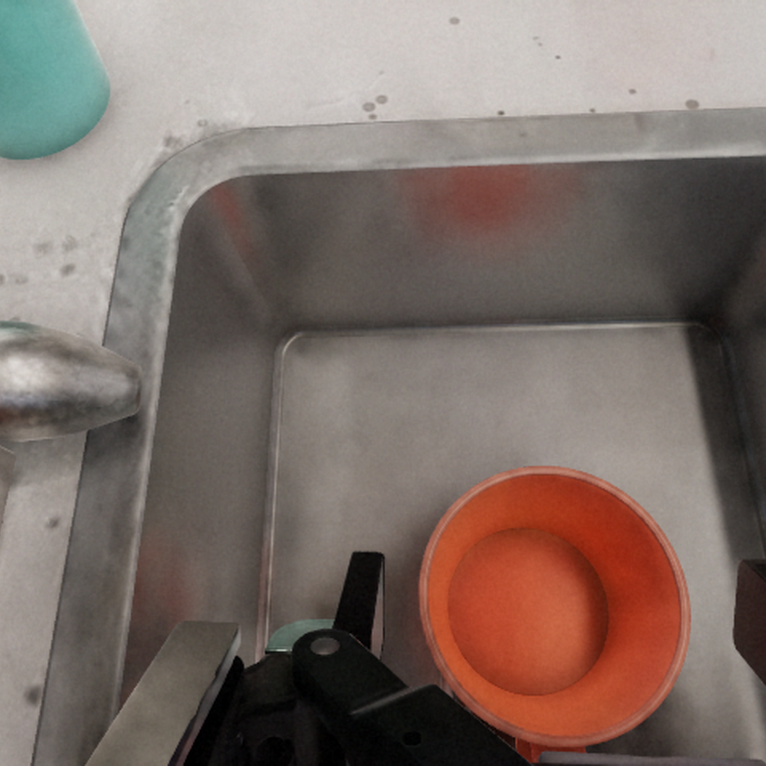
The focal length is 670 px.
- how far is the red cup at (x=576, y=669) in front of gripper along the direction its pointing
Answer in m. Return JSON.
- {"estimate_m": 0.006}
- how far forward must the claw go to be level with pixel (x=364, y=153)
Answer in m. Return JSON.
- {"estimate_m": 0.012}
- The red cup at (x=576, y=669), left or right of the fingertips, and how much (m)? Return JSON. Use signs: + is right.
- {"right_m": 0.010}
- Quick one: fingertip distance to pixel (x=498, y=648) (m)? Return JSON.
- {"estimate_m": 0.031}
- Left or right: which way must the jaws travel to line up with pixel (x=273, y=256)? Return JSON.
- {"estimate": "left"}
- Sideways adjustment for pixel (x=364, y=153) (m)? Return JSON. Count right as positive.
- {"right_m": -0.045}
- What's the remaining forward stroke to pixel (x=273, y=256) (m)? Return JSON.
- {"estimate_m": 0.033}
